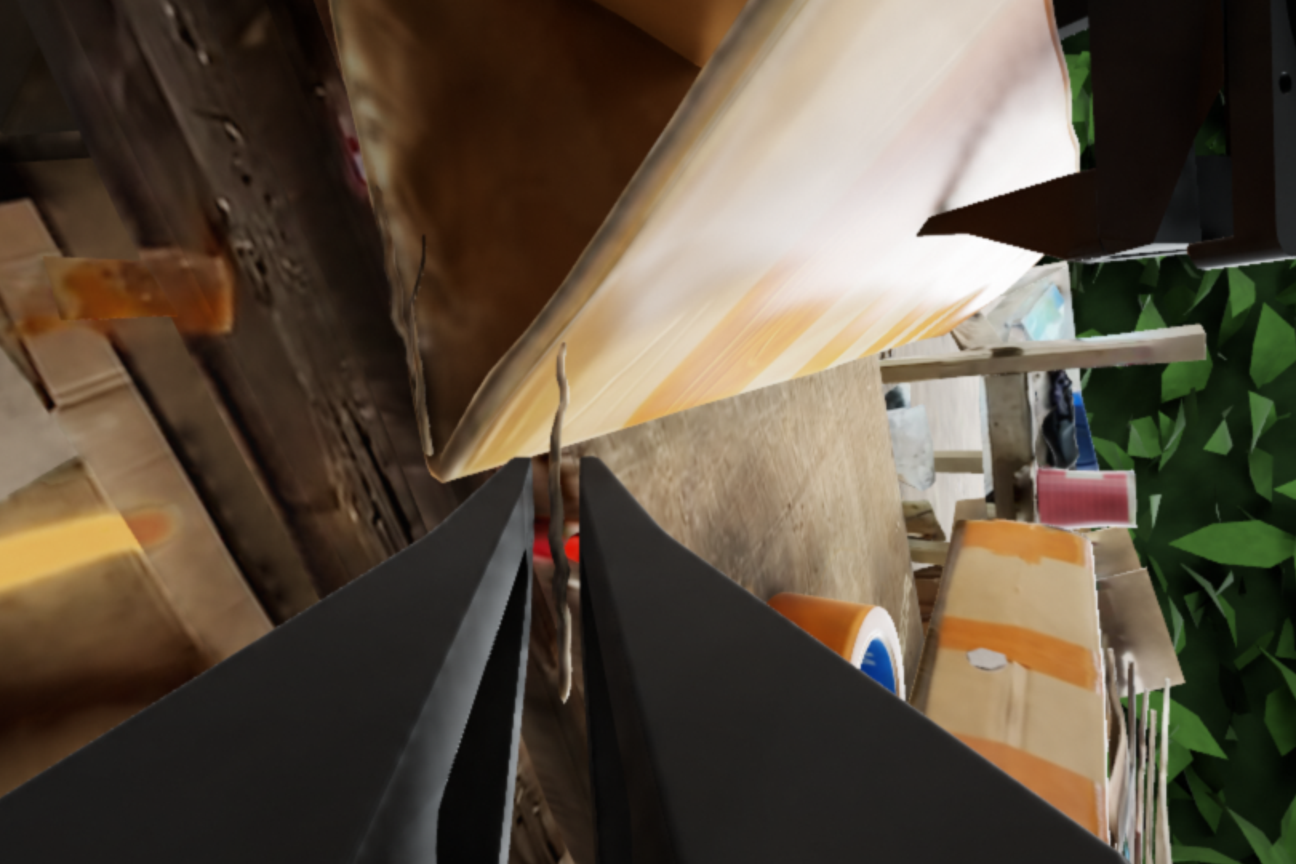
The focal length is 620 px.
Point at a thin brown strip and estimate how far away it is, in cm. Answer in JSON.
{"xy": [559, 559], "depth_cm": 9.2}
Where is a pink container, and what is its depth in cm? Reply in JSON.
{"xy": [1119, 509], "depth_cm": 98.2}
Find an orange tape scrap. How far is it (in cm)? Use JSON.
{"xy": [130, 292], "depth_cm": 21.5}
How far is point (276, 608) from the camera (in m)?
0.389
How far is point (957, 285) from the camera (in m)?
0.366
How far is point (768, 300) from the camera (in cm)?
16.9
